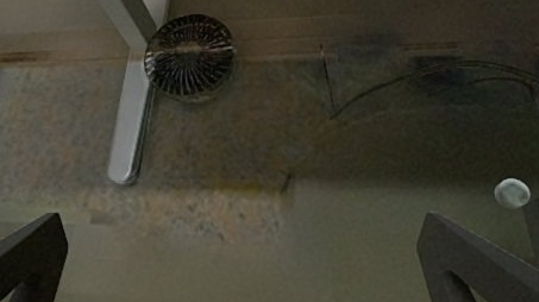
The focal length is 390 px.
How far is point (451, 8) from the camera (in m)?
0.905
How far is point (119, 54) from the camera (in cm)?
99.7
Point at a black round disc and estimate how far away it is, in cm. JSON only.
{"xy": [170, 61], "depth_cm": 85.3}
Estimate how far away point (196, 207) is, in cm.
78.6
